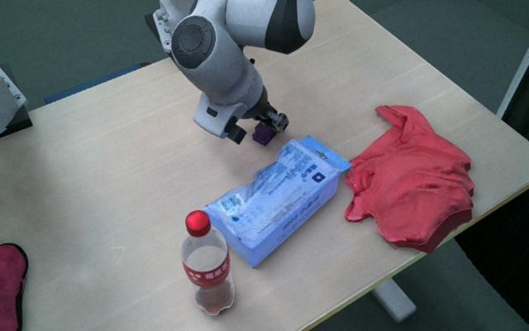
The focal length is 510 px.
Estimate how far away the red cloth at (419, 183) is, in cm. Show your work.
Real span ≈ 22.5 cm
Edge pixels: (360, 154), (471, 209)
Span in the image = √((471 - 360)² + (209 - 154)²) = 124 px
Distance = focal length × real span / span in the image = 510 × 22.5 / 124 = 92.5 cm
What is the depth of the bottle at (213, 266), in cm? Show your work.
Real span ≈ 6.2 cm
Edge pixels: (186, 276), (230, 261)
Span in the image = √((230 - 186)² + (276 - 261)²) = 46 px
Distance = focal length × real span / span in the image = 510 × 6.2 / 46 = 68.7 cm
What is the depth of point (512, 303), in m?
1.285
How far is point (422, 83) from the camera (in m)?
1.106
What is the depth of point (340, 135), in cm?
101.5
